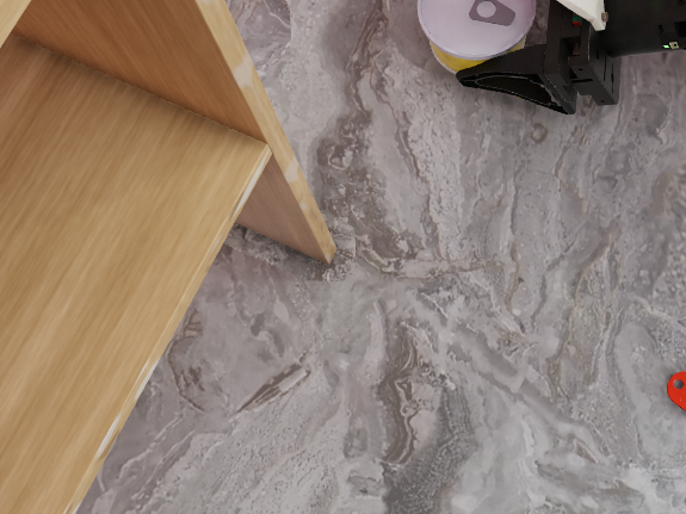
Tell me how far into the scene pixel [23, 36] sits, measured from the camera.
48.1cm.

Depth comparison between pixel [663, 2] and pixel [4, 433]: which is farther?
Pixel [663, 2].

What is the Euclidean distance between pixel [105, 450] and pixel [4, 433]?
4.3cm.

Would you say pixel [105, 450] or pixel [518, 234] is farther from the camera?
Pixel [518, 234].

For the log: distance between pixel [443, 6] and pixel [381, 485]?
30.2cm.

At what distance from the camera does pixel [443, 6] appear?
62.2cm.

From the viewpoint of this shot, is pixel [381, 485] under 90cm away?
Yes.

